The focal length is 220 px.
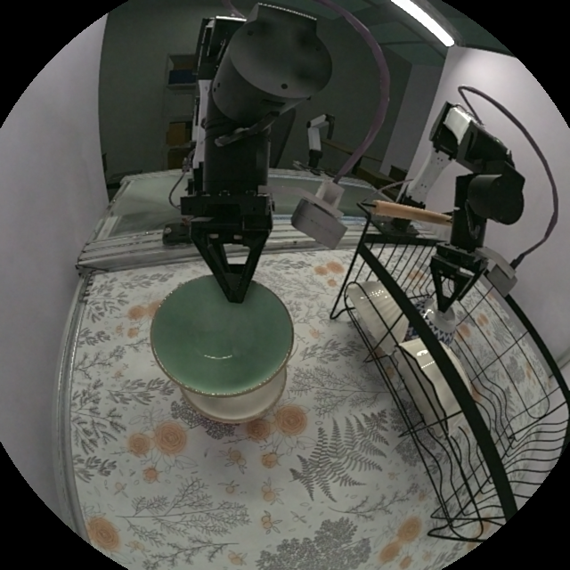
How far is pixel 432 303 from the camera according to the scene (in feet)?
1.079

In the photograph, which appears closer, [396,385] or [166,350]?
[166,350]

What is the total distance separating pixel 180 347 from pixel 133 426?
13.7 cm

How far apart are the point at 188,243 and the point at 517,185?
553 millimetres

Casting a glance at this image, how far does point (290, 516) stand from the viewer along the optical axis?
0.485 ft

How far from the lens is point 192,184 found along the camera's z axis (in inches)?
13.68

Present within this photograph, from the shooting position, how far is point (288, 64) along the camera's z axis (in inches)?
2.84

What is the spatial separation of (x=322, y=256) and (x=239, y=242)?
1.107ft

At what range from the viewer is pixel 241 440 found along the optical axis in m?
0.208

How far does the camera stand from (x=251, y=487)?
0.168 metres

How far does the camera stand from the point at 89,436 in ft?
0.493

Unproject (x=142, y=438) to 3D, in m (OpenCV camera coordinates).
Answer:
(-0.164, 0.176, 0.177)

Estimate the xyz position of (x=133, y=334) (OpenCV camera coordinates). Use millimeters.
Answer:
(-223, 72, 271)

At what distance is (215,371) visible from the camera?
0.623 feet

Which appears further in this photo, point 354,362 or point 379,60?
point 354,362

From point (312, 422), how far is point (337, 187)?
26.4cm
